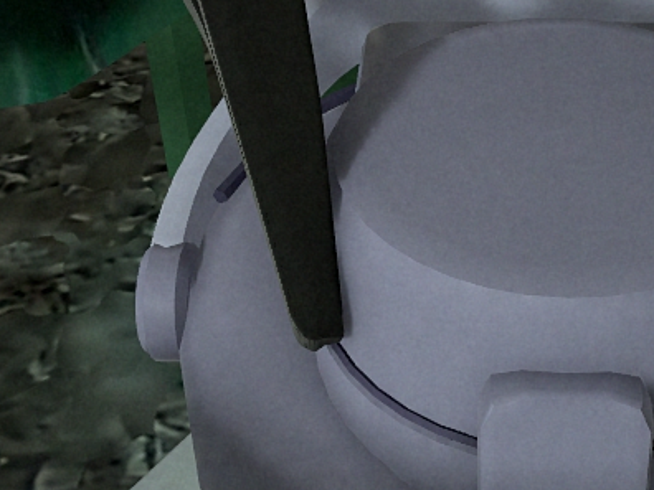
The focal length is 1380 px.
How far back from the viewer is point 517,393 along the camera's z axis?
0.304 feet

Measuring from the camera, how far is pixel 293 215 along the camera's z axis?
0.101m

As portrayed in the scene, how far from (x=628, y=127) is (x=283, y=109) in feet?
0.086

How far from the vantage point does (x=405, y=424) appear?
0.103 meters

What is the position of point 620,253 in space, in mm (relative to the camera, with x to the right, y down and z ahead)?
(20, 1, 93)

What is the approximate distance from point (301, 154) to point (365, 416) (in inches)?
0.84

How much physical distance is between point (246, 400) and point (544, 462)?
30 millimetres

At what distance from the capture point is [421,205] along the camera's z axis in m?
0.098

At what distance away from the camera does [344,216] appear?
100 millimetres

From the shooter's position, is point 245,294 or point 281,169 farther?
point 245,294

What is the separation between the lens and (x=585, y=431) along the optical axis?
0.093 m

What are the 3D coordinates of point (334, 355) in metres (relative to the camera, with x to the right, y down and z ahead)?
(0.001, 0.009, 0.109)

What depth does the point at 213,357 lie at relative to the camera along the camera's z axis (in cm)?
12.0

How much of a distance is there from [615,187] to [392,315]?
0.061 feet

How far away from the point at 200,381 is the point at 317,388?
0.042ft

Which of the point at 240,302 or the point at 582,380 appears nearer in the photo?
the point at 582,380

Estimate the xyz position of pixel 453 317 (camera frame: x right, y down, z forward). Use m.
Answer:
(0.009, 0.005, 0.094)

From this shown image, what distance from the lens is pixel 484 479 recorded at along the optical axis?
0.096 meters

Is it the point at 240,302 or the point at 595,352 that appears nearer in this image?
the point at 595,352

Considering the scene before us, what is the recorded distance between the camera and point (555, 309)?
3.60 inches
